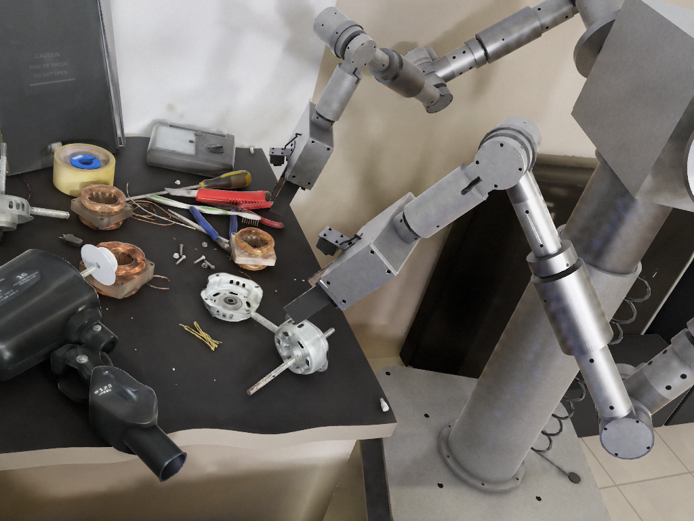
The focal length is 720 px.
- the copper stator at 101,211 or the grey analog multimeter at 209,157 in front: The copper stator
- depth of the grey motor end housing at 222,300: 106 cm
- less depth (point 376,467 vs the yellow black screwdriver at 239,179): The yellow black screwdriver at 239,179
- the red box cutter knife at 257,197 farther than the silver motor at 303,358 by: 36 cm
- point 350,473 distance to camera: 179 cm
